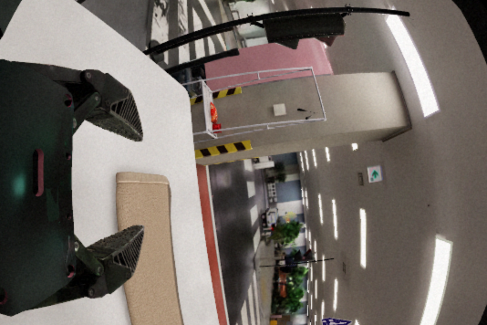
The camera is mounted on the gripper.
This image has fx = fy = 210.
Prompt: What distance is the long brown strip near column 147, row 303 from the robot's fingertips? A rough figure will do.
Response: I estimate 24 centimetres.

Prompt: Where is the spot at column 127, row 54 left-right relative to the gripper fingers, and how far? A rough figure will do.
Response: 13 centimetres to the left or so.

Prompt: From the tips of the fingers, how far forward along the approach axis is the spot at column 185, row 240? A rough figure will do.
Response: Around 30 centimetres to go.

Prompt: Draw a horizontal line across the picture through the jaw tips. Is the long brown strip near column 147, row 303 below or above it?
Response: In the picture, the long brown strip near column 147, row 303 is below the jaw tips.

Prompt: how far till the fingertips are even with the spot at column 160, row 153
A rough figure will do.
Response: The spot at column 160, row 153 is 24 centimetres ahead.

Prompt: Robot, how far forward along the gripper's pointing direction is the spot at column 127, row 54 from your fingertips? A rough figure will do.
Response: 13 centimetres more.

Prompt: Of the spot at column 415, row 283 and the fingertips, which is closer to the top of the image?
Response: The fingertips are closer to the top edge than the spot at column 415, row 283.

